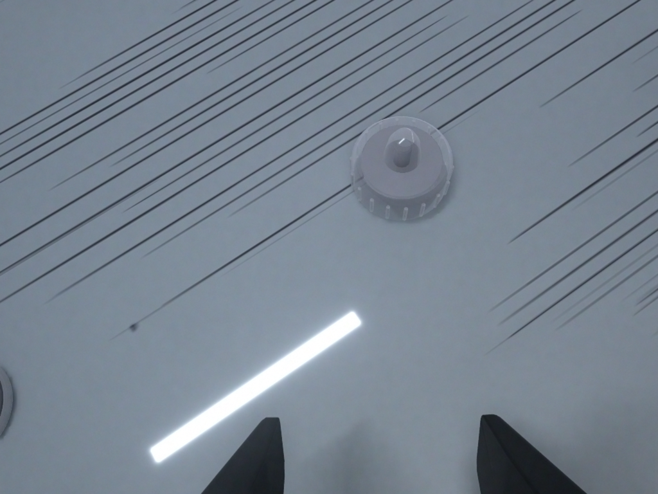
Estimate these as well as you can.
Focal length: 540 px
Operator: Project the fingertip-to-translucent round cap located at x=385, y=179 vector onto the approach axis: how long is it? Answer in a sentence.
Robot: Measured along the approach axis, the fingertips are short of the translucent round cap located at x=385, y=179 by 7.0 centimetres.
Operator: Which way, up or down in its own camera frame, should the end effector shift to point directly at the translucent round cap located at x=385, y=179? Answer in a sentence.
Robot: In the wrist camera frame, the gripper points at the translucent round cap located at x=385, y=179 by going up.
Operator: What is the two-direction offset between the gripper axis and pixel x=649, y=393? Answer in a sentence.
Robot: To center pixel x=649, y=393 on the tool axis, the gripper moves 7.5 centimetres right and 1.8 centimetres down.
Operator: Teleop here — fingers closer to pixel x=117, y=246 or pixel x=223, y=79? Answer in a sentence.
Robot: Between pixel x=117, y=246 and pixel x=223, y=79, the closer to the fingers is pixel x=117, y=246.
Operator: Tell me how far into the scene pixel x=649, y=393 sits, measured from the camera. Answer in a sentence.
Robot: Pixel x=649, y=393 lies at roughly 14.4 centimetres from the camera.
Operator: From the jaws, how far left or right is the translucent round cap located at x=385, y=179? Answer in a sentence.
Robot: To line the gripper up with the translucent round cap located at x=385, y=179, it needs to move 0.5 centimetres right.
